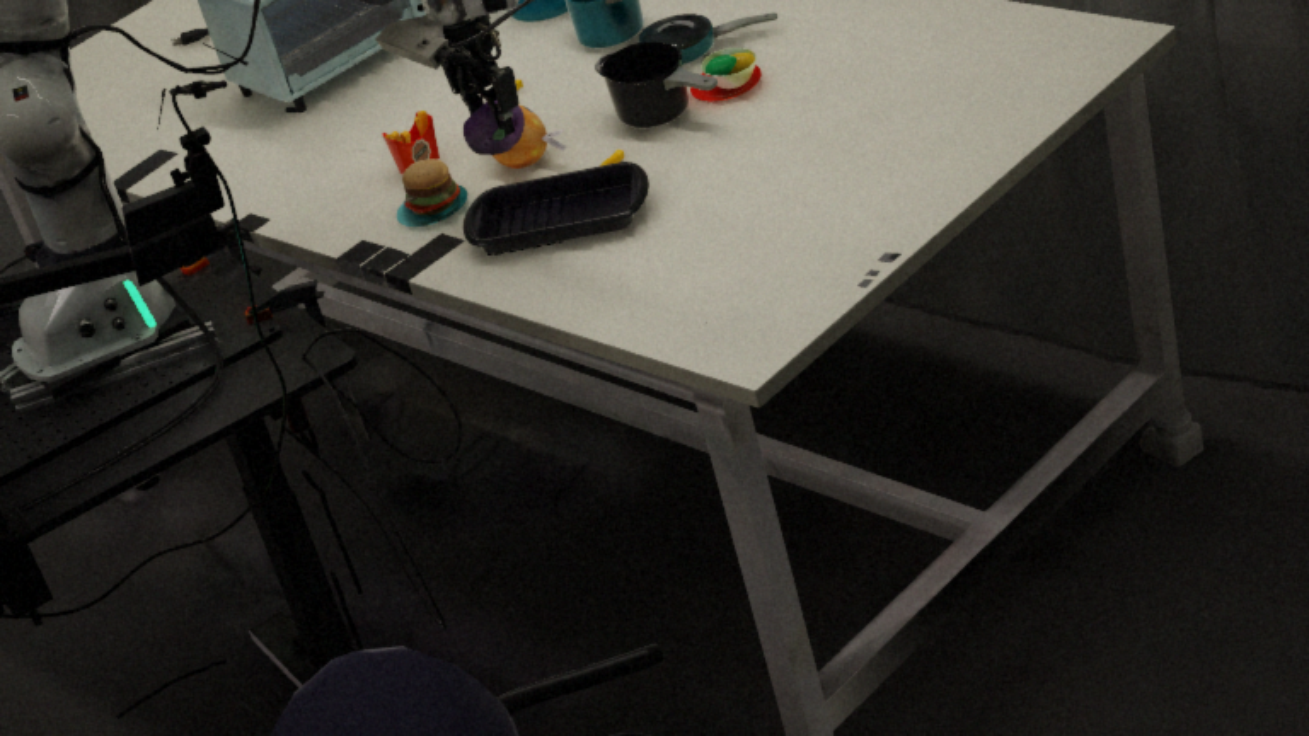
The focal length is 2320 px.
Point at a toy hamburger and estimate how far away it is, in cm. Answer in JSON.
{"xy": [437, 189], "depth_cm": 320.8}
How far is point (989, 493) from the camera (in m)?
3.713
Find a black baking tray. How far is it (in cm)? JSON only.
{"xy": [547, 212], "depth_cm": 316.7}
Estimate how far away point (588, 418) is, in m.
4.154
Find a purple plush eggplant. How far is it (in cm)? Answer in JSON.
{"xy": [481, 133], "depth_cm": 307.4}
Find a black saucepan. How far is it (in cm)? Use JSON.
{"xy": [636, 67], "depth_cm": 335.8}
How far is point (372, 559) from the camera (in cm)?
395.4
